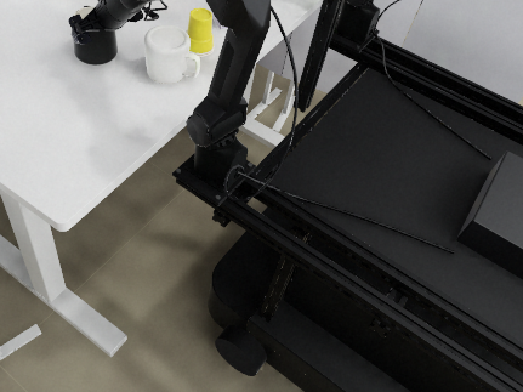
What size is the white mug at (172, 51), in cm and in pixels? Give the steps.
Real span ≈ 11.9 cm
Edges: (172, 25), (172, 83)
Apparent span = 83 - 25 = 58 px
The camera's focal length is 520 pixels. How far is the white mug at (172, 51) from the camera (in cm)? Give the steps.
Distance = focal length * real span / apparent span = 520 * 11.9 / 58 = 106.7 cm
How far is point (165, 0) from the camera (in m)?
1.297
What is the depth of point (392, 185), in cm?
106.0
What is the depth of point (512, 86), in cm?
158.9
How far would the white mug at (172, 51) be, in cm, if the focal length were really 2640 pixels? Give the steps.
Distance = focal length * real span / apparent span = 2640 * 11.9 / 58 = 541.7 cm
